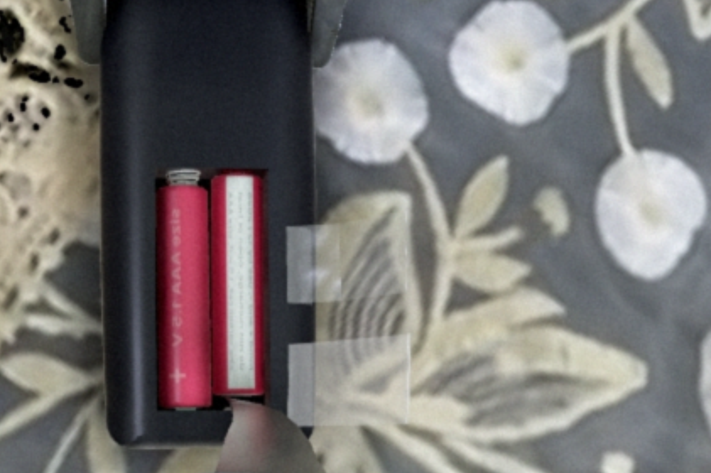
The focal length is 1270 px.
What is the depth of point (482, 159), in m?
0.276
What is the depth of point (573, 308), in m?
0.277
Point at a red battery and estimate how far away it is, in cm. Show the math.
Position in the image: (186, 282)
Endpoints: (157, 298), (209, 297)
Apparent span = √((209 − 157)² + (298 − 297)²) = 52 px
Actual span ≈ 1.0 cm
Distance = focal length × actual span / apparent span = 1270 × 1.0 / 52 = 24.4 cm
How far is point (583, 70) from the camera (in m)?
0.279
